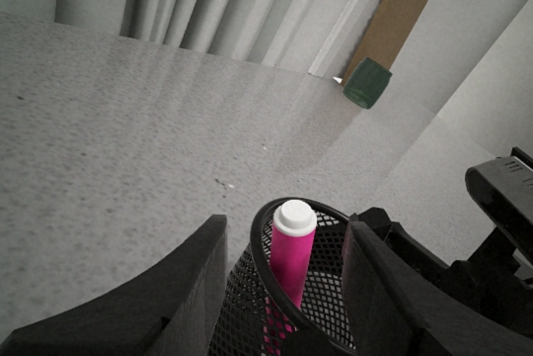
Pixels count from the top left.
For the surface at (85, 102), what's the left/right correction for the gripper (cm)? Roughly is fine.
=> Left: 19 centimetres.
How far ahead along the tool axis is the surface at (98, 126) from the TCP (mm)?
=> 211 millimetres.
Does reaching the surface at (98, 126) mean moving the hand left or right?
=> Left.
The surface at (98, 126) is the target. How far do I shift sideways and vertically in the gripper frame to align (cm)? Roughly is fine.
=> Left: 17 centimetres / down: 2 centimetres.
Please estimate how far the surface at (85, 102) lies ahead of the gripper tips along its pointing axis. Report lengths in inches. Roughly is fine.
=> 9 inches.
